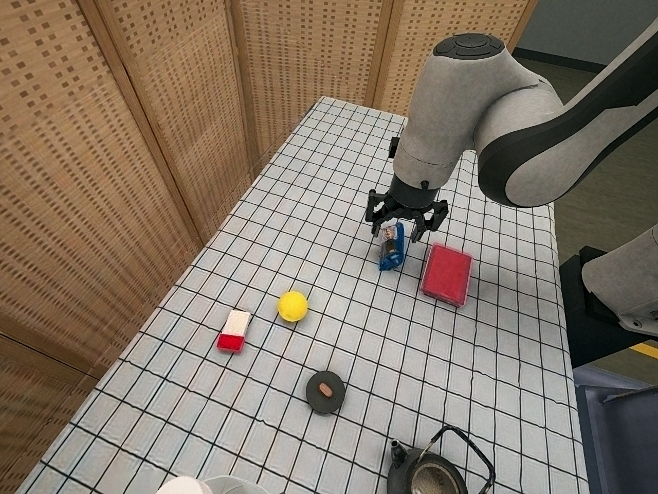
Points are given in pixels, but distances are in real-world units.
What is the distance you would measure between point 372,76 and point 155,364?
43.22 inches

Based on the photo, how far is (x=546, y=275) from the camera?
63.8 centimetres

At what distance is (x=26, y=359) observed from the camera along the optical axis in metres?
0.620

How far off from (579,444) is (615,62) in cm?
51.3

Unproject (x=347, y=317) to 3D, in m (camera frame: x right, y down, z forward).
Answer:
(0.034, 0.127, 0.553)

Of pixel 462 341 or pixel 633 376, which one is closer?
pixel 462 341

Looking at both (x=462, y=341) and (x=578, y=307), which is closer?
(x=462, y=341)

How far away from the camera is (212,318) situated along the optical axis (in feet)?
1.755

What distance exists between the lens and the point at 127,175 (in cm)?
72.3

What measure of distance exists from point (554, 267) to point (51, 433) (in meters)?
1.225

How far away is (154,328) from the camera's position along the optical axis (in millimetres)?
518

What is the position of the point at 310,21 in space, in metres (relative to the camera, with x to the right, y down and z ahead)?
(-0.060, -0.716, 0.979)

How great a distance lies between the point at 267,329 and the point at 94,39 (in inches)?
24.37

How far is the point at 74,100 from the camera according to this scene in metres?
0.567

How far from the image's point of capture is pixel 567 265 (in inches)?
27.29

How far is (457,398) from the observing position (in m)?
0.486
